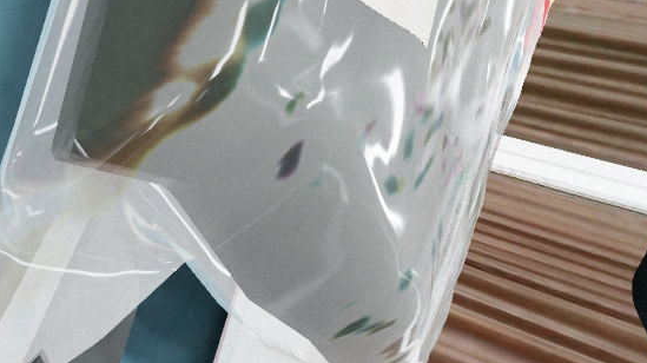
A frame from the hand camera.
the spot at pixel [433, 2] fingertip range - 3.6 cm.
forward gap from the fingertips along the gripper's axis to the spot at pixel [396, 0] - 0.5 cm.
